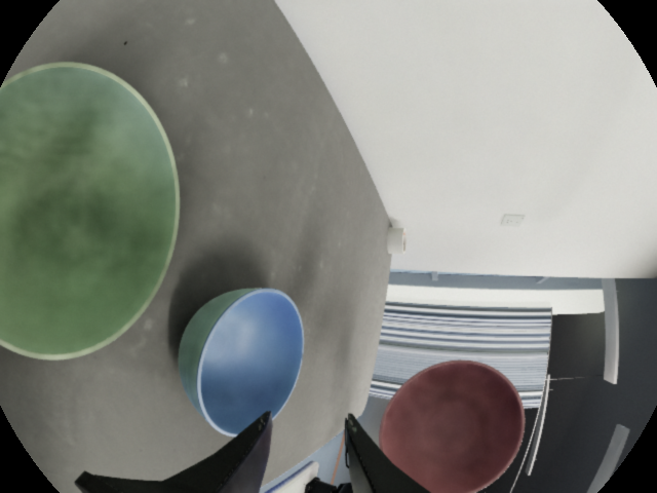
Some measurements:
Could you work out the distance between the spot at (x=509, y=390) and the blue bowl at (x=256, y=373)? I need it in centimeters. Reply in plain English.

The distance separating the spot at (x=509, y=390) and the blue bowl at (x=256, y=373) is roughly 28.0 cm.

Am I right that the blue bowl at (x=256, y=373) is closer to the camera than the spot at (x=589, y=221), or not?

Yes

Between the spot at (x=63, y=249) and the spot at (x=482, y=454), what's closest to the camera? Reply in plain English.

For the spot at (x=63, y=249) versus the spot at (x=482, y=454), closer to the camera is the spot at (x=63, y=249).

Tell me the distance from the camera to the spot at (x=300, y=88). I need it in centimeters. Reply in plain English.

Relative to the camera, the spot at (x=300, y=88) sits at a depth of 36.3 cm.

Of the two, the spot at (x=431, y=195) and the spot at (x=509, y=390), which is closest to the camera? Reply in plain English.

In the comparison between the spot at (x=431, y=195) and the spot at (x=509, y=390), the closer to the camera is the spot at (x=509, y=390).

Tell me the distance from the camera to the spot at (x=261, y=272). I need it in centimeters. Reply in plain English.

From where the picture was taken, the spot at (x=261, y=272) is about 31.2 cm away.

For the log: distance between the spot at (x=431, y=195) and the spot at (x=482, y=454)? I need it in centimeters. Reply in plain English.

A string stretched from the spot at (x=431, y=195) to the spot at (x=482, y=454) would measure 72.5 cm.

